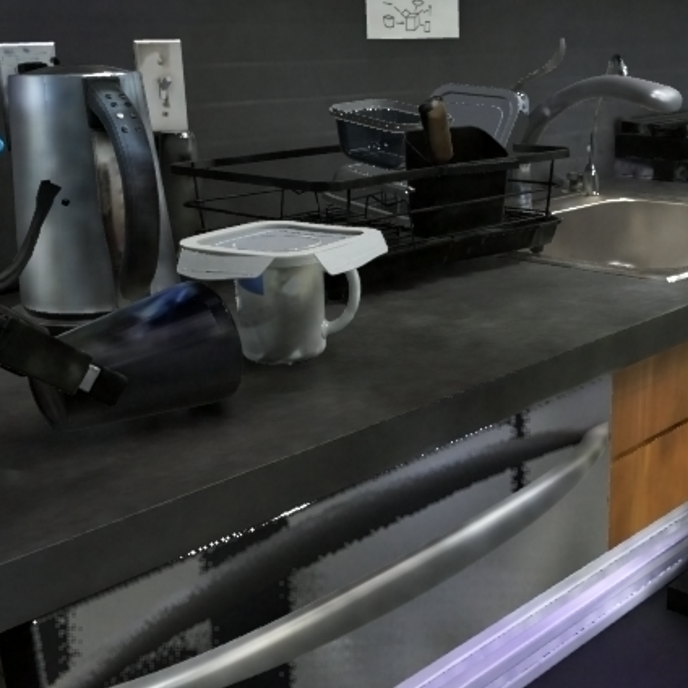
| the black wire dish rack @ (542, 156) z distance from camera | 1166 mm. |
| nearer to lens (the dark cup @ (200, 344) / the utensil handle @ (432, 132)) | The dark cup. |
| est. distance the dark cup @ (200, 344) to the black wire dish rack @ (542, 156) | 614 mm. |
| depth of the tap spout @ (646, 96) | 1292 mm. |
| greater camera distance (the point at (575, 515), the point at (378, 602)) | The point at (575, 515). |
